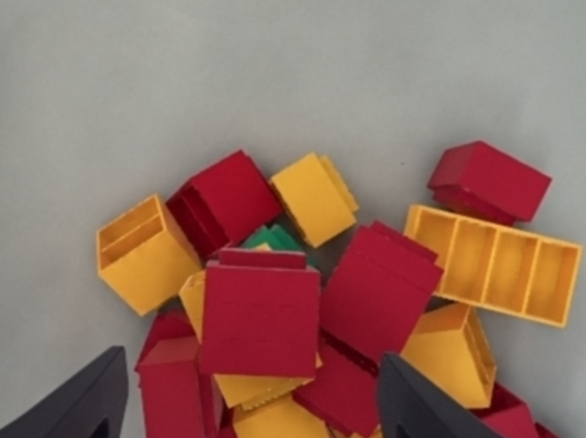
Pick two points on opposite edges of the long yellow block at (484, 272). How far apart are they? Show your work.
True span ≈ 3.2 cm
Opposite edges: (477, 305), (497, 224)
Span in the image = √((497 − 477)² + (305 − 224)²) = 83 px
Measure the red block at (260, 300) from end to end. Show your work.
True span ≈ 3.4 cm
Opposite edges: (257, 376), (263, 249)
Span in the image = √((263 − 257)² + (376 − 249)²) = 127 px
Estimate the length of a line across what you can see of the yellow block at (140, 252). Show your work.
True span ≈ 4.4 cm
Opposite edges: (117, 217), (171, 299)
Span in the image = √((171 − 117)² + (299 − 217)²) = 98 px
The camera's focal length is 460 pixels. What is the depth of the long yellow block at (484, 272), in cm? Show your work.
Distance = focal length × true span ÷ span in the image = 460 × 3.2 ÷ 83 = 17.7 cm
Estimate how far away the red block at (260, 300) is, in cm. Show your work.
Distance = focal length × true span ÷ span in the image = 460 × 3.4 ÷ 127 = 12.3 cm
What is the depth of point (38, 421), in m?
0.070
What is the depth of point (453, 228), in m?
0.174
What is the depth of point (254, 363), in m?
0.124
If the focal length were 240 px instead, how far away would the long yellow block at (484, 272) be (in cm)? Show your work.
Distance = focal length × true span ÷ span in the image = 240 × 3.2 ÷ 83 = 9.3 cm
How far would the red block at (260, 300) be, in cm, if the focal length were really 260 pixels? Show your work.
Distance = focal length × true span ÷ span in the image = 260 × 3.4 ÷ 127 = 7.0 cm
